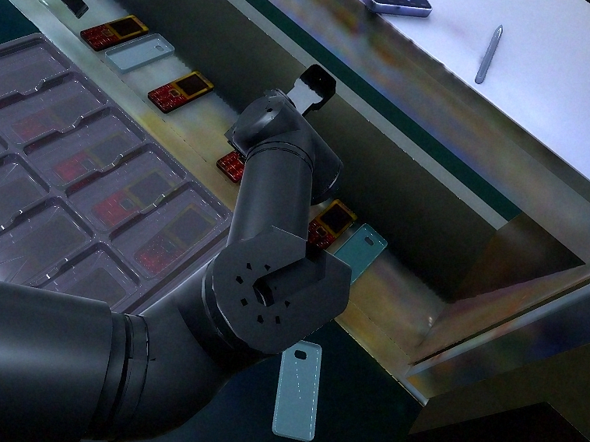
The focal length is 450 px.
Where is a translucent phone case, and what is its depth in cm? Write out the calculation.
Location: (296, 405)
Edges: (292, 438), (304, 340)
Span in pixels = sqrt((304 - 292)^2 + (438 - 340)^2) = 99 px
Real span: about 14.1 cm
Distance from the camera = focal length * real span / span in pixels = 450 * 14.1 / 99 = 64.1 cm
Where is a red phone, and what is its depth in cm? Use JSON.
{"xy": [179, 91], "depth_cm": 89.1}
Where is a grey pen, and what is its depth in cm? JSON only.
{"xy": [493, 43], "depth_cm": 50.4}
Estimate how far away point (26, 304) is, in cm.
23.5
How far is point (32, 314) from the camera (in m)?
0.232
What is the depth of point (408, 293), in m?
0.809
